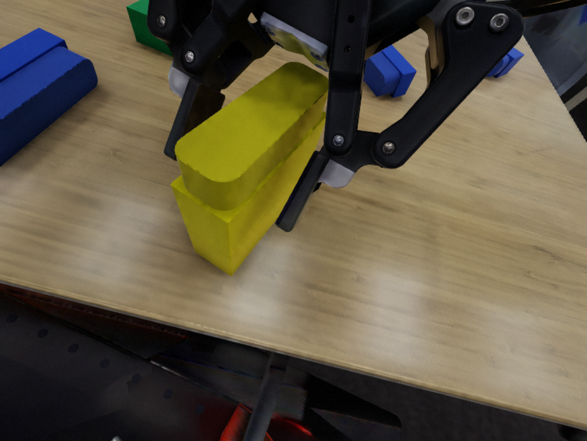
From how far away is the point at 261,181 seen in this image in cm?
11.8

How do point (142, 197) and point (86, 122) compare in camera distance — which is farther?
point (86, 122)

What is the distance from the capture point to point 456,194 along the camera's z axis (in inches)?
9.97

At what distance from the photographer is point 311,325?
165 millimetres

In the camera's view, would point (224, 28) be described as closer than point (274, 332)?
Yes

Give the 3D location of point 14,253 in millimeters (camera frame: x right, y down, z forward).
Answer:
(-168, 20, 151)

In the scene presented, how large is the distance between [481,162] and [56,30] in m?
0.473

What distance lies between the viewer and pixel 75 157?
0.622ft

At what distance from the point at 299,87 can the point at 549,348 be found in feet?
0.850

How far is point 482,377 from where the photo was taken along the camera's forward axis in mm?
170

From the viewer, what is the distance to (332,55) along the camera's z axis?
0.089 m

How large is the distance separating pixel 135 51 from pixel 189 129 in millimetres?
225

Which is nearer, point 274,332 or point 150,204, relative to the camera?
point 274,332

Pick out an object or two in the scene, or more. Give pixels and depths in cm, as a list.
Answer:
- large yellow block (213,253): 15.0 cm

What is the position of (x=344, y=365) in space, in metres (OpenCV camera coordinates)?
(0.032, 0.090, 0.157)

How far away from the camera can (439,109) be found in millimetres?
87

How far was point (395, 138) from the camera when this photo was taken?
0.304ft

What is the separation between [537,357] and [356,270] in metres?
0.146
